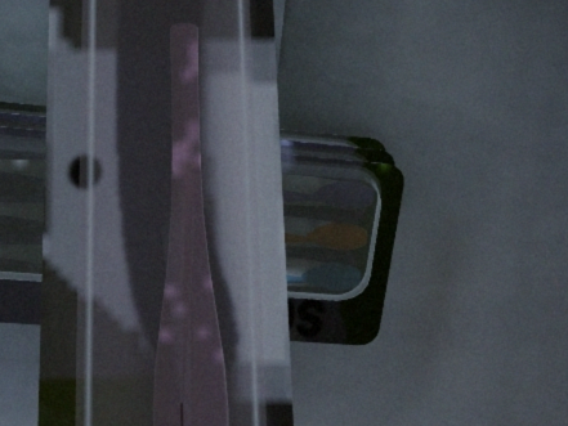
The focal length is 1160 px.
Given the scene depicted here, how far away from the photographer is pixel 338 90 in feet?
1.74

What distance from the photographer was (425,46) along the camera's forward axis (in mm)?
531

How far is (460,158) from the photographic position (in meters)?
0.55

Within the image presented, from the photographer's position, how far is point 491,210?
1.823 ft

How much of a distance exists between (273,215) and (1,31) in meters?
0.35

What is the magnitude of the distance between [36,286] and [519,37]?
24.7 cm

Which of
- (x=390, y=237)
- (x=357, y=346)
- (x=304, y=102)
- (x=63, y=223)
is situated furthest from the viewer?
(x=357, y=346)

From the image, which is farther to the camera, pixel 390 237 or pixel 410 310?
pixel 410 310

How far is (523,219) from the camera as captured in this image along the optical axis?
559mm

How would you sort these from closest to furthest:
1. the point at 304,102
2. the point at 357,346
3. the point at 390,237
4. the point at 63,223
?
the point at 63,223
the point at 390,237
the point at 304,102
the point at 357,346

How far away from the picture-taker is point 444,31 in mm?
530

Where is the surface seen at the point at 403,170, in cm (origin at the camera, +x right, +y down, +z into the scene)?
(5.6, -2.0, 54.5)

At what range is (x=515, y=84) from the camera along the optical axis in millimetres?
541

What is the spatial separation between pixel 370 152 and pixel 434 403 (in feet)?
0.53

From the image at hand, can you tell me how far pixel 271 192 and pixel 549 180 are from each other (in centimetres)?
39.1

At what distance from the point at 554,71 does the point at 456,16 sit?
0.177 feet

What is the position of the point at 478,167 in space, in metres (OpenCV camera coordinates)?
(0.091, -0.021, 0.549)

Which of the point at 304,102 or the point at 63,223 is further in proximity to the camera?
the point at 304,102

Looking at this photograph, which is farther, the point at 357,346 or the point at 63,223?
the point at 357,346

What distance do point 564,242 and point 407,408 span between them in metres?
0.11

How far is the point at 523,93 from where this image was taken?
543mm

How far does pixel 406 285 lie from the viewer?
0.56 m

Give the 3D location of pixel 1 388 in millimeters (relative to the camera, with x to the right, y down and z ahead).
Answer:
(-133, 83, 548)
